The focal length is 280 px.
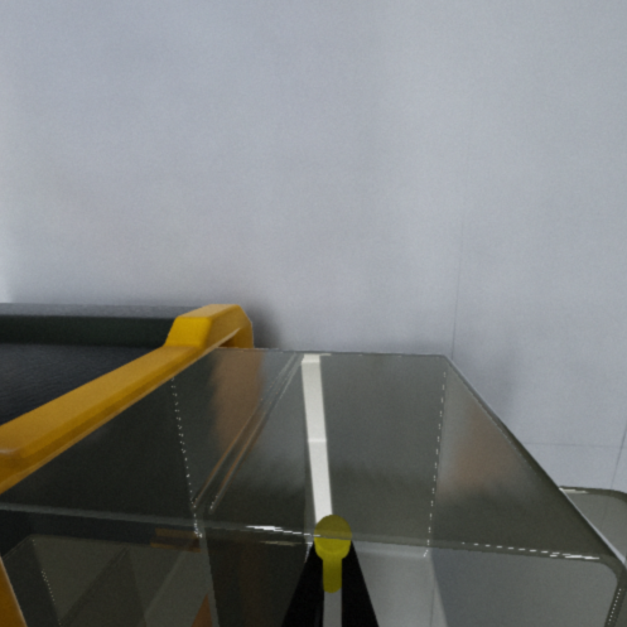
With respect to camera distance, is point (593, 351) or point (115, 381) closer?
point (115, 381)

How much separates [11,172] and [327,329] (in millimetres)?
180

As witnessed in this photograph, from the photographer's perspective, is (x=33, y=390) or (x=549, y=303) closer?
(x=33, y=390)

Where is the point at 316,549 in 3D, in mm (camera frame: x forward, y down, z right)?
(85, 73, 2)

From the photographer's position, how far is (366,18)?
11.4cm

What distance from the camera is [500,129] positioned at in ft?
0.367

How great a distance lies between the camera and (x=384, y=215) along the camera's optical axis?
0.129 metres

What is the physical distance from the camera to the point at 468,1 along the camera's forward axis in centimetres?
10.5

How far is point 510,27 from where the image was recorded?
0.104 meters

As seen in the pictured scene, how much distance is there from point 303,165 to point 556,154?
11.1cm

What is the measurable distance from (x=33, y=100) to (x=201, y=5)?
0.307 ft

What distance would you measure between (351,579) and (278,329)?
0.344 feet

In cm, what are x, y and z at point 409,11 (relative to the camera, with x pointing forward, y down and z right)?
(11.0, -12.2, 4.1)

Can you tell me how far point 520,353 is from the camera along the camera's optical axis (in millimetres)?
130

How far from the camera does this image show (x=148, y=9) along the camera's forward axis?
0.130m

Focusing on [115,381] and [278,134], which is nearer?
[115,381]

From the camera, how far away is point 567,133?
0.107 meters

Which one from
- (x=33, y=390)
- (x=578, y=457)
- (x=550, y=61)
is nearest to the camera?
(x=33, y=390)

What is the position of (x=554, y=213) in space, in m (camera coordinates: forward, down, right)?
(0.114, -0.045, 0.110)

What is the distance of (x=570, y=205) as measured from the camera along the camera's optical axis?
0.368ft

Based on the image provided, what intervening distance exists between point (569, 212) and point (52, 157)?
24.9cm

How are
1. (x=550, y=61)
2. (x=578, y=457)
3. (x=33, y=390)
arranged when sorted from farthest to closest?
(x=578, y=457) > (x=550, y=61) > (x=33, y=390)

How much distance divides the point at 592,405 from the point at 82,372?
217 millimetres
